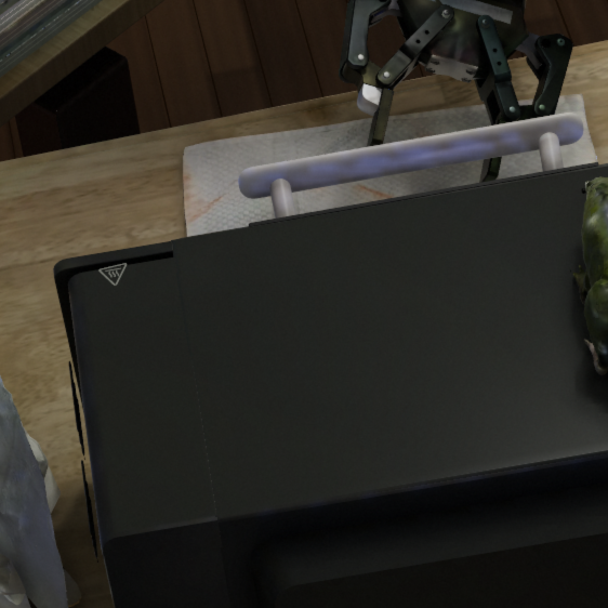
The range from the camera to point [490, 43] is 1.98 m.
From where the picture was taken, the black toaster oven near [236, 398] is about 1.75 m away.
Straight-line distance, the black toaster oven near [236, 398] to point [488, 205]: 0.20 m.
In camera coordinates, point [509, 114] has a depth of 1.97 m.
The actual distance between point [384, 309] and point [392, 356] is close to 0.04 m.
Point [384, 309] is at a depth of 1.78 m.
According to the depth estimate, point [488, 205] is 1.83 m from the camera.
